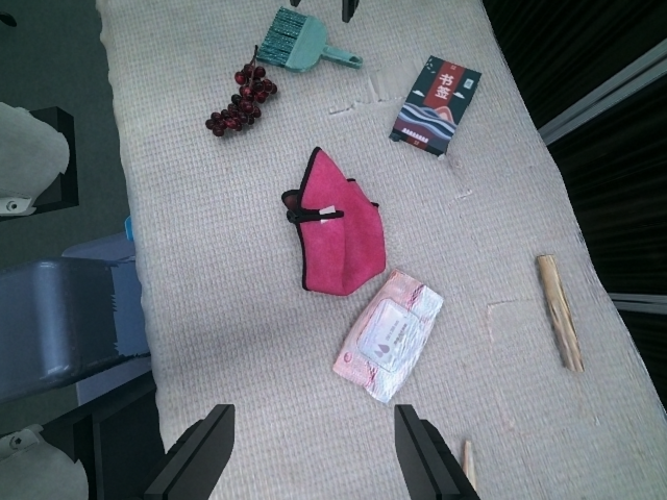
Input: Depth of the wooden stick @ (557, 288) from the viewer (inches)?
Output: About 12.1 inches from the camera.
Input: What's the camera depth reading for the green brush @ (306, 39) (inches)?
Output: The green brush @ (306, 39) sits about 14.8 inches away.
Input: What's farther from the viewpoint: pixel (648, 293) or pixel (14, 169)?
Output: pixel (648, 293)
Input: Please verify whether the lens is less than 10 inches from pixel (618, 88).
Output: no
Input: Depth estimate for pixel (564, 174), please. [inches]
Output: Roughly 21.7 inches.
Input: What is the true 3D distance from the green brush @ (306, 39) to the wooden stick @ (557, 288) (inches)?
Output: Straight line: 23.2 inches.
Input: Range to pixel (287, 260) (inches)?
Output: About 13.1 inches from the camera.
